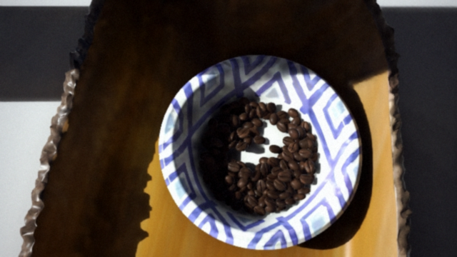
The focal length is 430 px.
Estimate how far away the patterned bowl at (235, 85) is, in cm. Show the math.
Real size ≈ 14.9 cm
Opposite edges: (216, 64), (305, 241)
Apparent size = √((305 - 216)² + (241 - 64)²) = 198 px
Depth = focal length × real size / apparent size = 430 × 14.9 / 198 = 32.4 cm
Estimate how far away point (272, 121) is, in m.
0.36
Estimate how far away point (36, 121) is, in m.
0.37
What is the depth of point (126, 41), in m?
0.36
